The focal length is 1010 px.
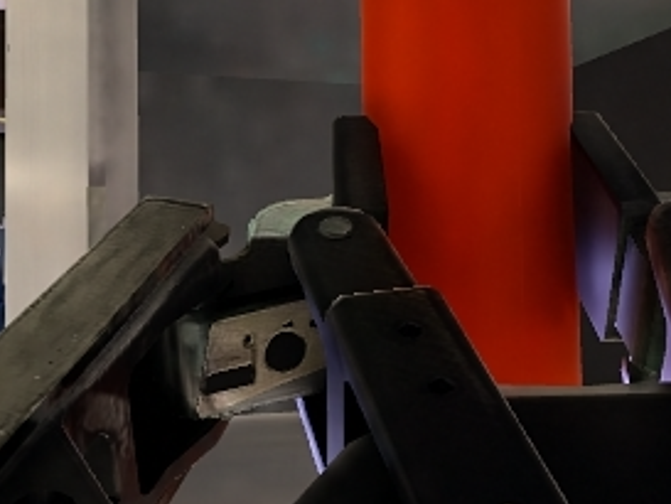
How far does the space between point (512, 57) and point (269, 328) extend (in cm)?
6.0

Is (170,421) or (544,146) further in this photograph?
(544,146)

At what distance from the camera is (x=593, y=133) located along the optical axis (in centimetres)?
15.8

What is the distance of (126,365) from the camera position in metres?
0.106

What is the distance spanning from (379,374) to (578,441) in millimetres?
20

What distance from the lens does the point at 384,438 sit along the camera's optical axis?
0.294 feet

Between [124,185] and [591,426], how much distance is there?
10.0 cm

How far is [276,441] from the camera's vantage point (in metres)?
0.362

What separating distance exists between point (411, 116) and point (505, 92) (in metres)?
0.014

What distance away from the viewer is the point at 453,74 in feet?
0.500

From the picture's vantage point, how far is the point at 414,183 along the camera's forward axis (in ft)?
0.504

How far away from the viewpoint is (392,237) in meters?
0.156

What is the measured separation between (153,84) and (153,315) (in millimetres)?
357

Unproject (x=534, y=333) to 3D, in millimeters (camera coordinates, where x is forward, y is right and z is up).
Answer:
(150, 29, -12)

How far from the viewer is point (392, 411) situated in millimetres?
90

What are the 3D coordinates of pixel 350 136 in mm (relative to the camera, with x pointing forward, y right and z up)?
(157, 2, 18)

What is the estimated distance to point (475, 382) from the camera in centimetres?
9.3

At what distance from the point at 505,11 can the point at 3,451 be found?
102mm

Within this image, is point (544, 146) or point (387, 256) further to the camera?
point (544, 146)

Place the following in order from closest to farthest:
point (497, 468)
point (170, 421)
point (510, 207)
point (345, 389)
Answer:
point (497, 468) → point (345, 389) → point (170, 421) → point (510, 207)

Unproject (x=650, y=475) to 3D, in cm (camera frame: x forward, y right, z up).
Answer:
(9.2, 2.8, -2.0)

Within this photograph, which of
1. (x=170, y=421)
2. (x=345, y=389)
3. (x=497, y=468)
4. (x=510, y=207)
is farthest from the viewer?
(x=510, y=207)

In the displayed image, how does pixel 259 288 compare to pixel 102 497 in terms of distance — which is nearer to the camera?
pixel 102 497
